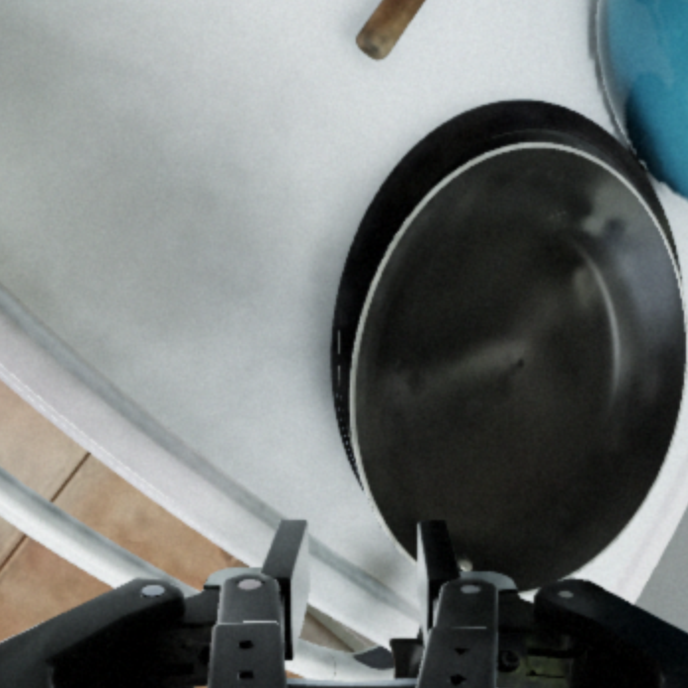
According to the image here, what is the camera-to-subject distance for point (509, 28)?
332 mm

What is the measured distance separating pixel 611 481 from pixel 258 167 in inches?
9.32

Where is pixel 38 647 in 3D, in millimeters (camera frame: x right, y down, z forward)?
(-52, 54, 110)

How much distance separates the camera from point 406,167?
305 millimetres

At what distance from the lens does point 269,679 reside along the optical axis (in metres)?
0.100

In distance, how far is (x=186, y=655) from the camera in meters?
0.134

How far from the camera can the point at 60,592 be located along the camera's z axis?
111.8 cm

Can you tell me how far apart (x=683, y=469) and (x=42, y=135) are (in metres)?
0.417

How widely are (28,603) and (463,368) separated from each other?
3.486ft

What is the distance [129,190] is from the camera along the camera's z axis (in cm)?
25.4

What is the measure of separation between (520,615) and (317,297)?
0.603ft

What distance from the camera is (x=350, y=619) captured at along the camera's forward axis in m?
0.314

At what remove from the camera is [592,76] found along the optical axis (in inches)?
14.35

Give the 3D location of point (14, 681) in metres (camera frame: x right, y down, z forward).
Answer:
(-0.052, 0.055, 0.099)

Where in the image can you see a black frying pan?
(515,418)
